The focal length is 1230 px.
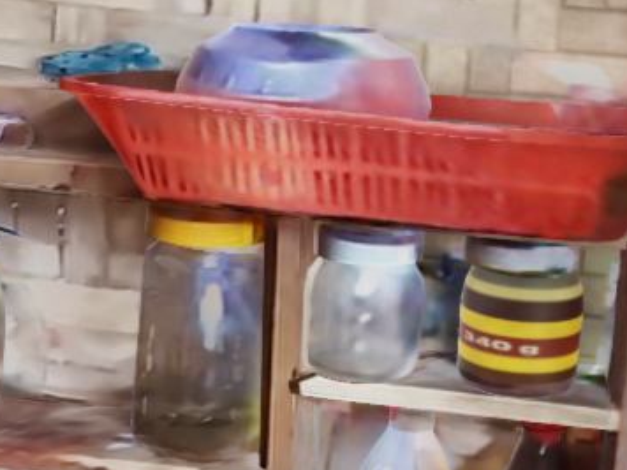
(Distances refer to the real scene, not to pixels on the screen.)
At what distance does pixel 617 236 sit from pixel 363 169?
0.13m

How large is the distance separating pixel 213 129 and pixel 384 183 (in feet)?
0.30

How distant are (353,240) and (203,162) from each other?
0.348 feet

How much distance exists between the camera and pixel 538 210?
1.996 ft

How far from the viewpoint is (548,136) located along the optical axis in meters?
0.58

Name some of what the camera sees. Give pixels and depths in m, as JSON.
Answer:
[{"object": "glass jar", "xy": [340, 308], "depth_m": 0.710}, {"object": "red basket", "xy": [206, 168], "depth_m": 0.645}]

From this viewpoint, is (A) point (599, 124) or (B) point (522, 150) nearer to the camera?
(B) point (522, 150)

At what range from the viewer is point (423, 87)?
2.187 ft

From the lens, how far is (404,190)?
62.2cm

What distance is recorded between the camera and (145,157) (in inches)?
25.69

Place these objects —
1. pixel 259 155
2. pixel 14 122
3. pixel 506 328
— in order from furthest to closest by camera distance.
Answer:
pixel 14 122 > pixel 506 328 > pixel 259 155

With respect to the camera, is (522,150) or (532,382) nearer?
(522,150)

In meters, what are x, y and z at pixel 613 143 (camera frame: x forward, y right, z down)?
(0.579, 0.143, -0.044)

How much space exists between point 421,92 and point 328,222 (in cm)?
10.7

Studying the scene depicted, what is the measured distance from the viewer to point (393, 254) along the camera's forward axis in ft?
2.31

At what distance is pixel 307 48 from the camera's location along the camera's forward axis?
0.63 meters

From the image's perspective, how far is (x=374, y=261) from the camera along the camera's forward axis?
704 millimetres

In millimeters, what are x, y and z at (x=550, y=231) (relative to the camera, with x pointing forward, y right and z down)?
(612, 119, -2)
